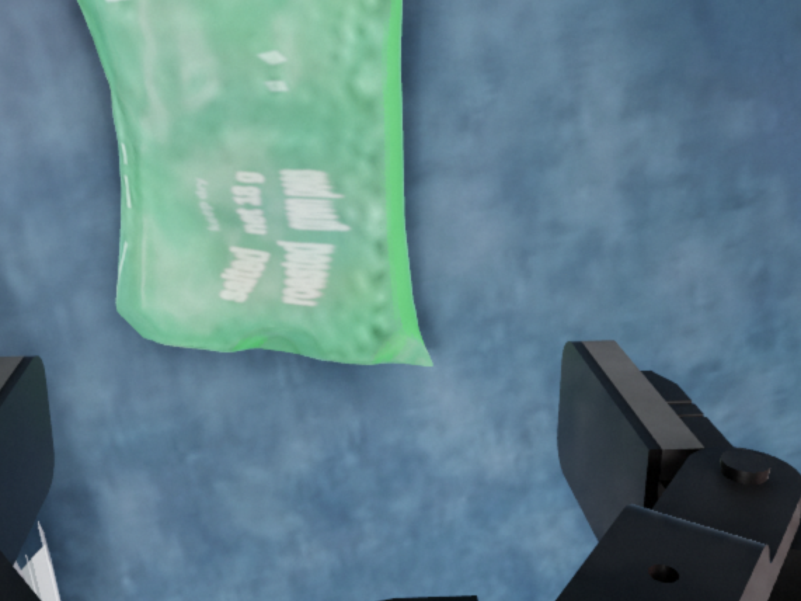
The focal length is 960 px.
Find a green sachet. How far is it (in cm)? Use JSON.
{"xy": [188, 27], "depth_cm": 18.7}
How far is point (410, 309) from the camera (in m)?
0.215
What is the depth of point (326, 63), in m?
0.189
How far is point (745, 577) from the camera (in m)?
0.079
